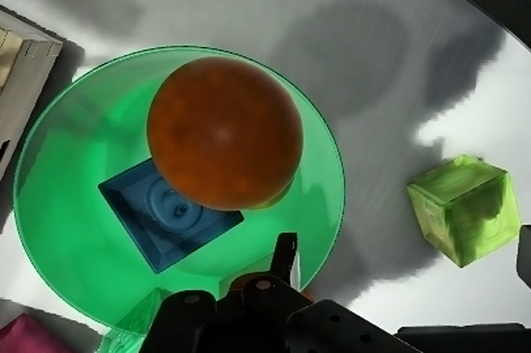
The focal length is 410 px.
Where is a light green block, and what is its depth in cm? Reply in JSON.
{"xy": [471, 218], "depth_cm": 28.2}
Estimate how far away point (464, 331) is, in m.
0.094
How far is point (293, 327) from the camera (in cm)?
9.2
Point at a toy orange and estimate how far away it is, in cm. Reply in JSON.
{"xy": [209, 158], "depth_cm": 15.7}
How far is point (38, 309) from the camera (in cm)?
27.8
